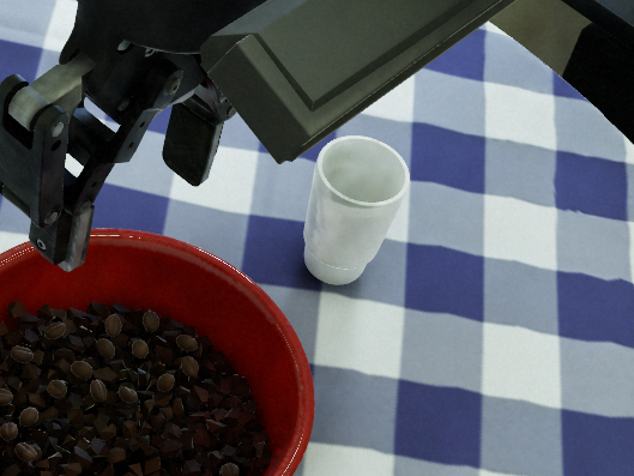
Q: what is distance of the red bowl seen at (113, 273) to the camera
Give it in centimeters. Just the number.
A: 75.3
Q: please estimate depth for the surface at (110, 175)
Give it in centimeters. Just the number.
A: 84.1
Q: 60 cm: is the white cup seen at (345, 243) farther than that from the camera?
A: Yes
